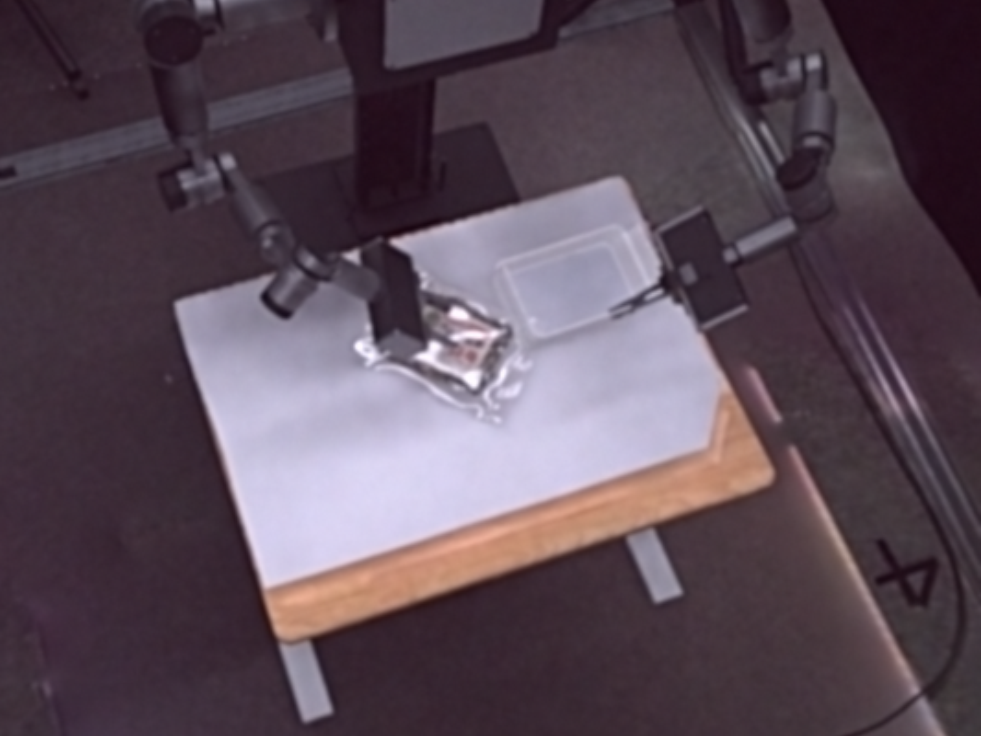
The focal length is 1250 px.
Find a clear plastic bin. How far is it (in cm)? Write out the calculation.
Position in the image: (543, 282)
Edge pixels: (504, 310), (656, 258)
Span in pixels = sqrt((656 - 504)^2 + (310 - 258)^2) = 161 px
Actual span: about 24.0 cm
Depth = focal length * actual span / span in pixels = 1250 * 24.0 / 161 = 186.3 cm
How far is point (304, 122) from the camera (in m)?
2.95
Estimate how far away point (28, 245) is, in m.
2.80
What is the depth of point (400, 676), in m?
2.42
